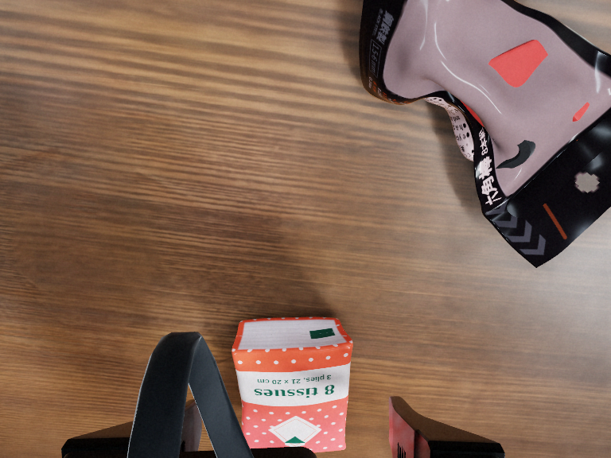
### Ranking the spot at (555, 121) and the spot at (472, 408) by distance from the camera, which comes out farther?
the spot at (472, 408)

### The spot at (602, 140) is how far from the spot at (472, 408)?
approx. 16.5 centimetres

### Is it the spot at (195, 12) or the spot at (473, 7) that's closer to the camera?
the spot at (473, 7)

